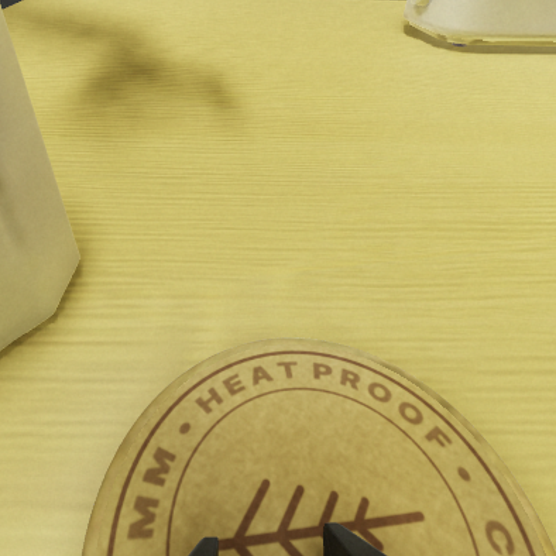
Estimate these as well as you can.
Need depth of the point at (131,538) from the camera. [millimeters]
78

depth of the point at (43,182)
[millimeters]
100

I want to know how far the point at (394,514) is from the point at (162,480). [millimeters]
51

